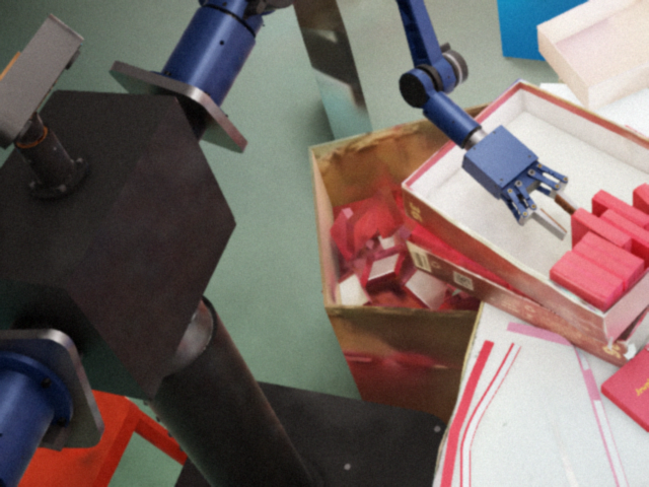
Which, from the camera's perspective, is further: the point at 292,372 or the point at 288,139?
the point at 288,139

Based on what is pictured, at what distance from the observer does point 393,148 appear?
2.094 m

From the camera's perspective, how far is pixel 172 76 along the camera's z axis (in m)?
1.196

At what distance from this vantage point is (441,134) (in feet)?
6.794

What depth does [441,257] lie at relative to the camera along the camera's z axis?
145.9 cm

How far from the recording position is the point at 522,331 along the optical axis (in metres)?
1.423

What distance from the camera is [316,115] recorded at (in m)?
2.970

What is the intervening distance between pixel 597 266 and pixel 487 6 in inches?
81.12

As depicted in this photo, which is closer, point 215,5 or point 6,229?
point 6,229

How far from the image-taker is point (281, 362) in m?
2.394

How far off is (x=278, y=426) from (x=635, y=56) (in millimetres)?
980

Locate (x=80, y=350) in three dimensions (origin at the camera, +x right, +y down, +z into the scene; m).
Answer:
(-0.283, 0.124, 1.044)

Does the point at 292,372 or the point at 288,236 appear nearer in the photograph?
the point at 292,372

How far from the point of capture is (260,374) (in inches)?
93.94

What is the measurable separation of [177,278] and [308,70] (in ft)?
6.865

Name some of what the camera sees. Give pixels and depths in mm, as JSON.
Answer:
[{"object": "red box", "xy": [610, 233], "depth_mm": 1273}]

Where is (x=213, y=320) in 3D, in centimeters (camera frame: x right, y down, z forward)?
(-15.9, 10.9, 128.6)

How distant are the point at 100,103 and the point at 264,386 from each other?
3.082ft
